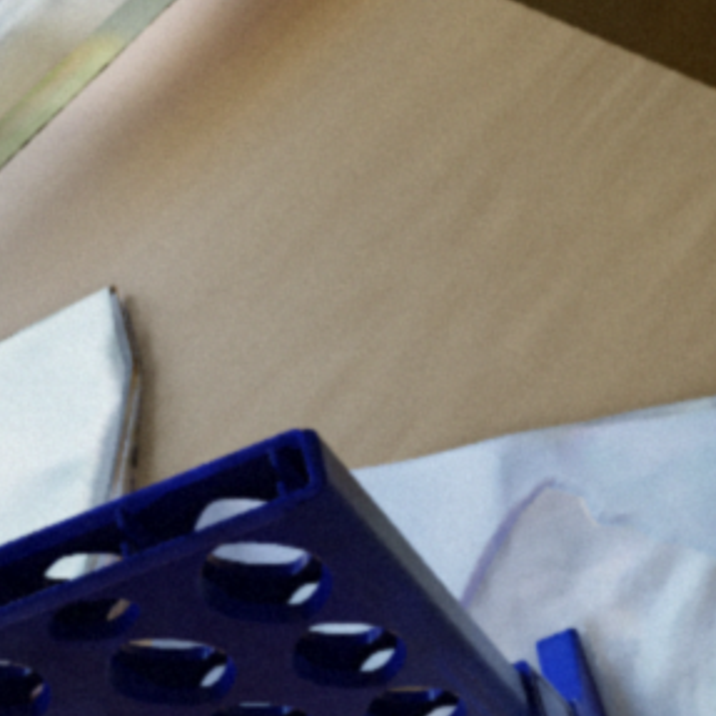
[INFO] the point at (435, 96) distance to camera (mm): 658
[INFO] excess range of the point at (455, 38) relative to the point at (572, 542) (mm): 161
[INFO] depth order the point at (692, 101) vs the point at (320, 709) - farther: point at (692, 101)
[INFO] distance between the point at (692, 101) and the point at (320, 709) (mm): 352
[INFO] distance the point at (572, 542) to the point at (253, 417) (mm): 160
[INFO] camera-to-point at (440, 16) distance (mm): 685
